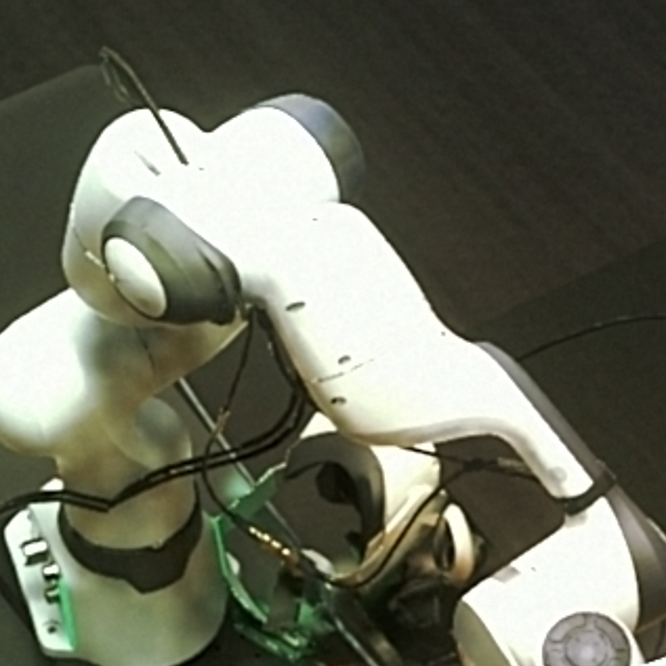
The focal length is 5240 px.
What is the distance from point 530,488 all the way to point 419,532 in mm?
1425

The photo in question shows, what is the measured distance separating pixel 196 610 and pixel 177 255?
24.94 inches

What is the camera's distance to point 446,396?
391.8cm

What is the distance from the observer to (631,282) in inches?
237.69

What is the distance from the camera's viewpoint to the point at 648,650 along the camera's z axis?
5639 mm

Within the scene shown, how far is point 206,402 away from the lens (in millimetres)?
4756

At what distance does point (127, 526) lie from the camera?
4358mm

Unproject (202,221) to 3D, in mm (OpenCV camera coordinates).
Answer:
(-97, -83, 3914)

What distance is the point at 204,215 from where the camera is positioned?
3917 mm

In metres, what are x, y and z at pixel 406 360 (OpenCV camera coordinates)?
(0.055, 0.020, 3.898)

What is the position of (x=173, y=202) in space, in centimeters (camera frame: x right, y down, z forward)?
(-11.9, -9.7, 392.3)

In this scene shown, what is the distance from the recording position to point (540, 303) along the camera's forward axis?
602.0 centimetres

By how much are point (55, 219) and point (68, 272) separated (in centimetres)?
79.6

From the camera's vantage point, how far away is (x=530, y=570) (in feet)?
13.11

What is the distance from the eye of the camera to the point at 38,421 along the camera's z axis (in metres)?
4.20

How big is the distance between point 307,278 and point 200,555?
0.62 meters
